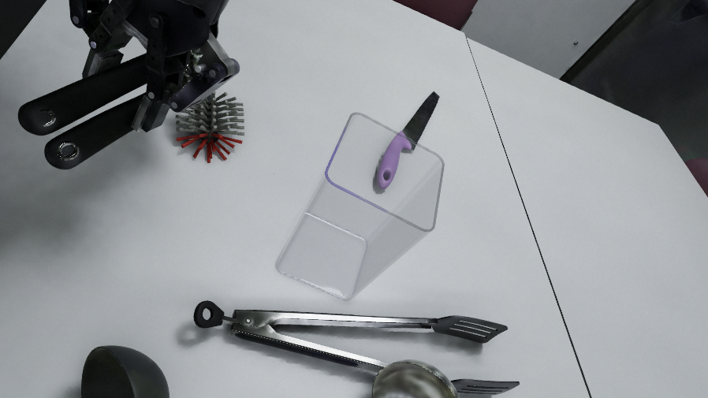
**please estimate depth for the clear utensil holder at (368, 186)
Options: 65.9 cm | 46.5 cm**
46.5 cm

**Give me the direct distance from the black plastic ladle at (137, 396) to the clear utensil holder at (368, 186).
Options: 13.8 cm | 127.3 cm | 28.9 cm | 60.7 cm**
28.9 cm

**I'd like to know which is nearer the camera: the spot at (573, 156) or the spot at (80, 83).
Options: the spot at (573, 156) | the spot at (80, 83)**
the spot at (80, 83)

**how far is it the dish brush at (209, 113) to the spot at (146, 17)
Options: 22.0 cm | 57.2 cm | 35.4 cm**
22.0 cm

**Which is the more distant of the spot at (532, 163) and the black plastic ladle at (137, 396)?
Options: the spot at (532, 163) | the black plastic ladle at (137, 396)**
the spot at (532, 163)

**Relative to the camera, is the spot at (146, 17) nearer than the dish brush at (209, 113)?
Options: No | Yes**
Yes

